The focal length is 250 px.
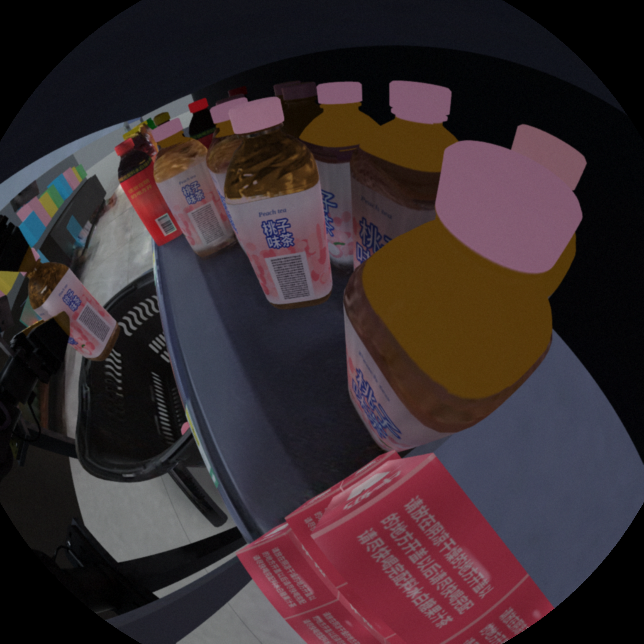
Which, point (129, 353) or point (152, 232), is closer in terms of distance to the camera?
point (152, 232)

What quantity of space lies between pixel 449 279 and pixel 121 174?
48.1cm

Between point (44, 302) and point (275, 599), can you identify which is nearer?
point (275, 599)

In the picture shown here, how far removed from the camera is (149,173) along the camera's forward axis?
30.3 centimetres

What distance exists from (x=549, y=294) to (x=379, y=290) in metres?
0.10

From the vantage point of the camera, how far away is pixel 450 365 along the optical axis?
66 mm

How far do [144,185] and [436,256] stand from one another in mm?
461

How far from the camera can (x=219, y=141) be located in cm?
20.0

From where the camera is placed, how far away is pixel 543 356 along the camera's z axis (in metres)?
0.07

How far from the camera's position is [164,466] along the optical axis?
0.31 metres

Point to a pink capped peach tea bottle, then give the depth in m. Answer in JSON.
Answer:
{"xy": [61, 283], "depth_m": 0.220}

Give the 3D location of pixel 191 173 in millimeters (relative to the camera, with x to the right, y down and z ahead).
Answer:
(-166, -189, 256)

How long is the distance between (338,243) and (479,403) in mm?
237

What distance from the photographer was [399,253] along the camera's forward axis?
0.08 m

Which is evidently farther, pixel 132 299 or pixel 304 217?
pixel 132 299

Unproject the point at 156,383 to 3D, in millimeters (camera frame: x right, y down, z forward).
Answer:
(-544, 202, 700)

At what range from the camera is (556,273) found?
8.8 centimetres

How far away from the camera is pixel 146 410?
0.58 m
